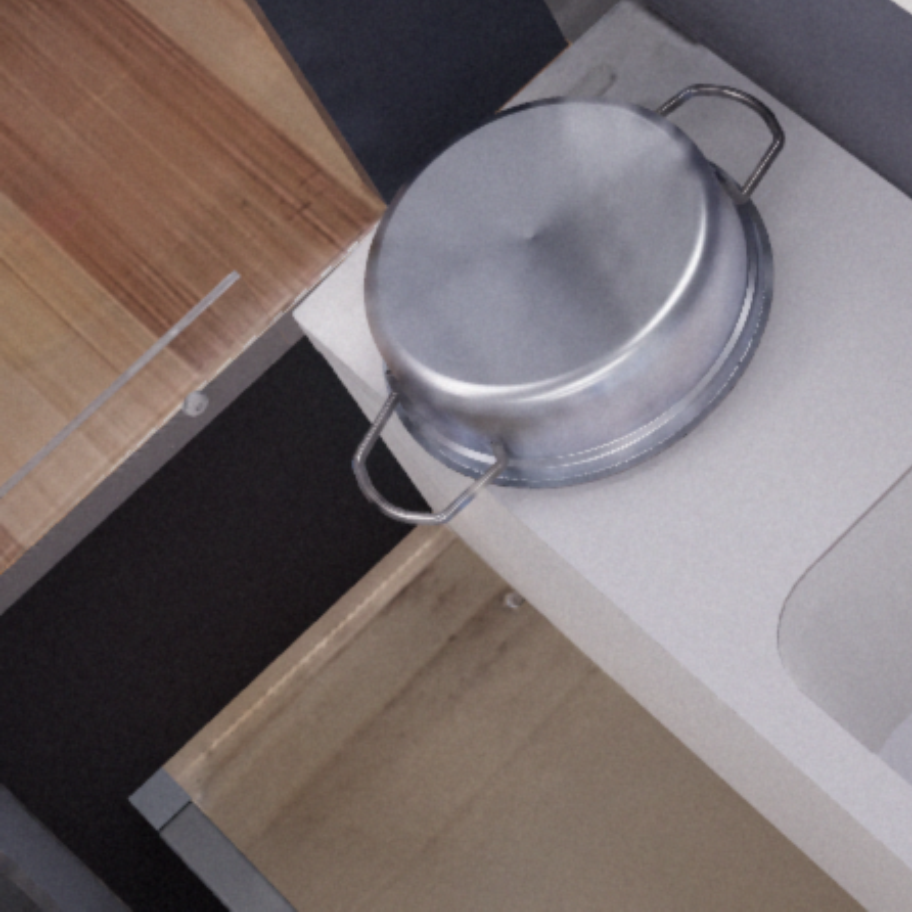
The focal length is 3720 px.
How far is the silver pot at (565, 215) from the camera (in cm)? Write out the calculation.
Physical span ≈ 9.6 cm
Edge pixels: (364, 291), (768, 317)
Apparent span = √((768 − 364)² + (317 − 291)²) = 405 px
Depth = focal length × physical span / apparent span = 3720 × 9.6 / 405 = 88.2 cm
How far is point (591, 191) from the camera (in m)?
0.878
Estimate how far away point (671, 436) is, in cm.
87.1
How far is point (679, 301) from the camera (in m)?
0.856
